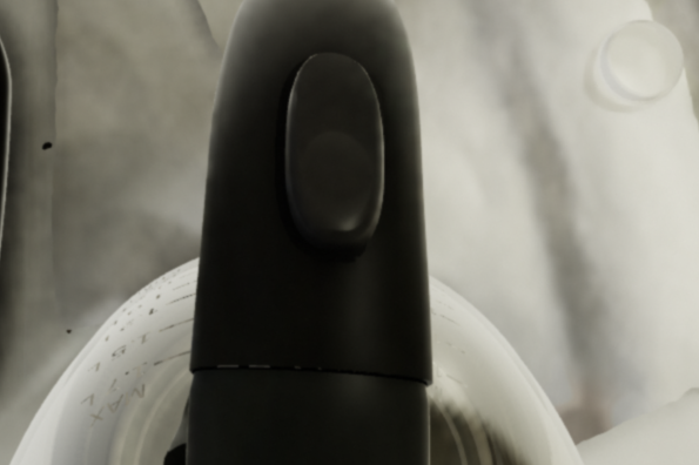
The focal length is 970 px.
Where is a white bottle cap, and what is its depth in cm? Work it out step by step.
Pixel: (626, 67)
Endpoints: (597, 62), (683, 62)
Size in the image = 683 - 597 = 86 px
Actual size ≈ 2.6 cm
Distance = focal length · actual size / size in the image = 970 · 2.6 / 86 = 29.3 cm
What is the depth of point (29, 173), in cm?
33.9
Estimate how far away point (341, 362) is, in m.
0.13
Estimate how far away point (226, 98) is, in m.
0.16
